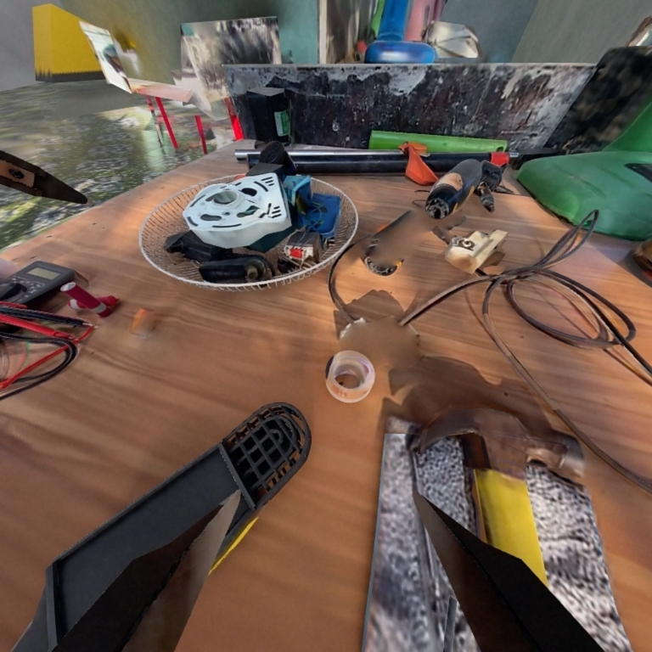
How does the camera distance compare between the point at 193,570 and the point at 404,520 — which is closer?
the point at 193,570

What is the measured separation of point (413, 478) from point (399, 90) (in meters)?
0.920

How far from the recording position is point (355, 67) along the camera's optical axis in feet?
1.860

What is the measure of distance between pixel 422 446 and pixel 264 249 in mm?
336

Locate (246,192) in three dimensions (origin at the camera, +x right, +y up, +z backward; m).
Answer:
(-0.114, 0.192, -0.283)

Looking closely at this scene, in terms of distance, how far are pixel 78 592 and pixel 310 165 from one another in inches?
27.75

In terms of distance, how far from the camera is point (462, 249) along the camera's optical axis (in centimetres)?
31.0

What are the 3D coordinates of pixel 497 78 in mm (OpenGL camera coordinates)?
(447, 646, -516)

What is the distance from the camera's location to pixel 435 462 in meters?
0.165

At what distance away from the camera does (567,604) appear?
0.124 metres

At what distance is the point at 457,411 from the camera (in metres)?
0.171

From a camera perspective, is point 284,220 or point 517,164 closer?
point 284,220

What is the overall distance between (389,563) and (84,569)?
181 millimetres

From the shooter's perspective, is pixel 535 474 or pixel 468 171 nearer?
pixel 535 474

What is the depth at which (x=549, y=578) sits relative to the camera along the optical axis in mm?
131

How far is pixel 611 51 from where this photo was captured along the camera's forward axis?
0.453 meters

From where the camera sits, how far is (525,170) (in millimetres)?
505
